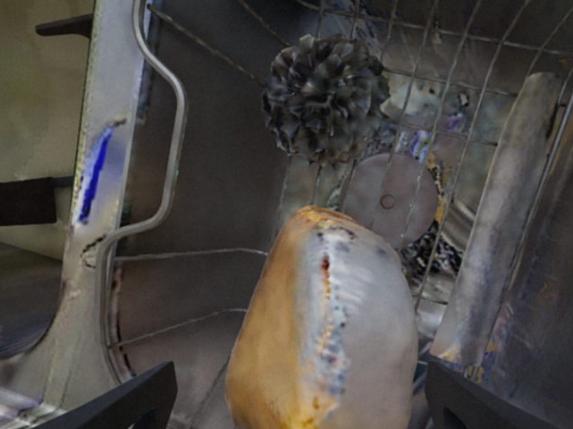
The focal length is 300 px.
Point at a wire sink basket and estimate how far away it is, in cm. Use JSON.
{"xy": [568, 109], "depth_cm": 19.4}
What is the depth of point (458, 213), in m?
0.319
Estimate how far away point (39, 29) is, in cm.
21.9
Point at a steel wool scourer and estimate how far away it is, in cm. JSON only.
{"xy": [335, 111], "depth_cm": 17.9}
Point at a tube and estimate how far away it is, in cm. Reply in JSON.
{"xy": [481, 261], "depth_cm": 19.8}
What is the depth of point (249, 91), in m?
0.235
